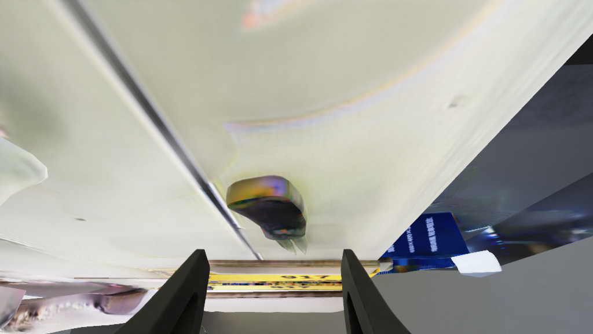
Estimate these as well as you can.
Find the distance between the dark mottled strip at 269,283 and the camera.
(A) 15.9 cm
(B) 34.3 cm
(B) 34.3 cm
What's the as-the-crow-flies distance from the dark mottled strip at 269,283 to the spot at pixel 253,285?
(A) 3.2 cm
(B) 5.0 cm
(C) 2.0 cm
(C) 2.0 cm
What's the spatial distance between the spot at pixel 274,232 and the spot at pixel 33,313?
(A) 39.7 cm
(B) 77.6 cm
(A) 39.7 cm
